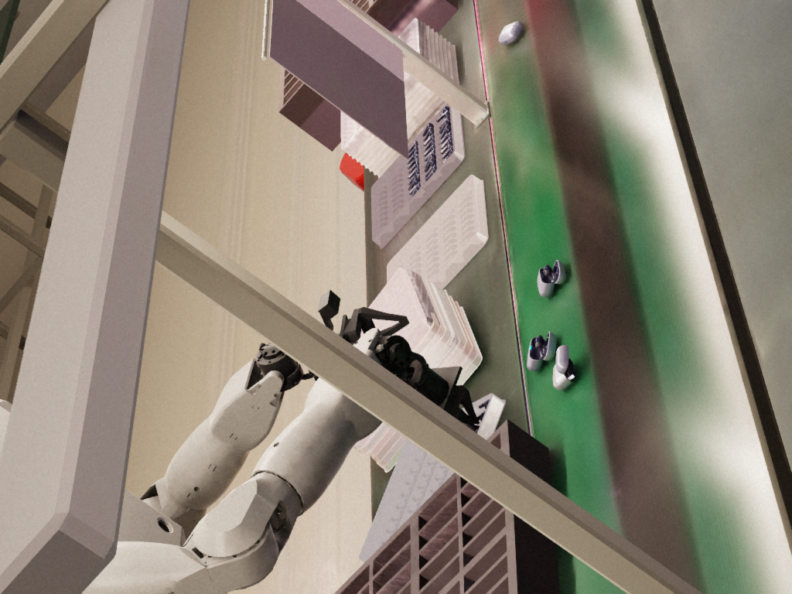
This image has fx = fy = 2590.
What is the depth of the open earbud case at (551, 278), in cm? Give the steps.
Real size ≈ 5.1 cm
Edges: (538, 286), (565, 271)
Size in pixels = √((565 - 538)² + (286 - 271)²) = 31 px
Depth = focal length · real size / size in pixels = 2590 · 5.1 / 31 = 426.1 cm
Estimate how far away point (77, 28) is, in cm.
238.6
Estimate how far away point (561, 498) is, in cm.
266.2
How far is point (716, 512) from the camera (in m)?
3.360
